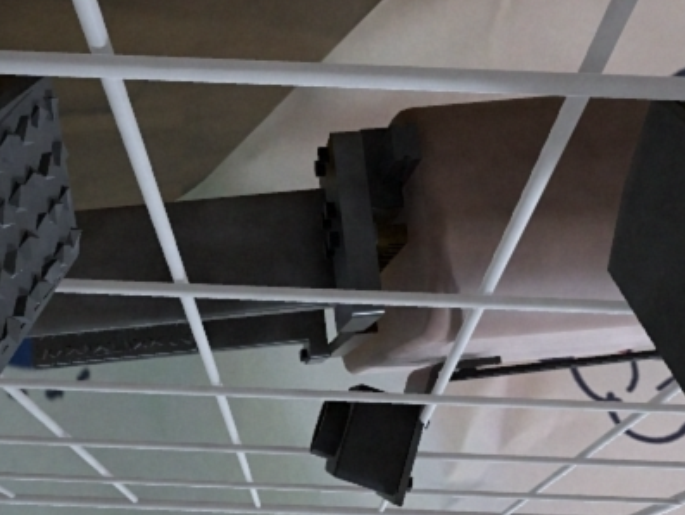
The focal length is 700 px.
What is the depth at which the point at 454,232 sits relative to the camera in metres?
0.125

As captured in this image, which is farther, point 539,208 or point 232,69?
point 539,208

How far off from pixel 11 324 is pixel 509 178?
0.088 metres

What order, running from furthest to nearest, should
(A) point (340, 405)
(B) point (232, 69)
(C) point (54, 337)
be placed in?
(C) point (54, 337) → (A) point (340, 405) → (B) point (232, 69)

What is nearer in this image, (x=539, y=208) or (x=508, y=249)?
(x=508, y=249)

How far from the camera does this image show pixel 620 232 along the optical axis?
92 millimetres

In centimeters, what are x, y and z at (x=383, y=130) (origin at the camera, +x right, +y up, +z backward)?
(0.8, 2.6, -14.1)

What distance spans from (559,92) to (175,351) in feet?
0.564

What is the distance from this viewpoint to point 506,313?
13.3cm

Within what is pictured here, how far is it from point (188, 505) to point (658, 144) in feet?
0.828

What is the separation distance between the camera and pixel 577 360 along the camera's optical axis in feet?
0.701

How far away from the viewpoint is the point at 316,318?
228 millimetres

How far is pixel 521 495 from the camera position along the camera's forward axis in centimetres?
24.4

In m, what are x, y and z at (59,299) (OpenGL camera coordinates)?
(-0.060, -0.009, -0.146)

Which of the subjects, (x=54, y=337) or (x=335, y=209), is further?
(x=54, y=337)

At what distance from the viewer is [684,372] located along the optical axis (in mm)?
75

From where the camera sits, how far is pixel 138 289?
0.112m

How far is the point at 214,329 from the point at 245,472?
4.9cm

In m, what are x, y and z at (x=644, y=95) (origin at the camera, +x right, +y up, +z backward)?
(0.030, 0.016, -0.070)

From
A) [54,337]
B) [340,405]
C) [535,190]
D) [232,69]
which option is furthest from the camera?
[54,337]

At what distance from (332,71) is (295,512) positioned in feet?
0.816

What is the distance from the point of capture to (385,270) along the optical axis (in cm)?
16.7

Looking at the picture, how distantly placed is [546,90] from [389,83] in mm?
16
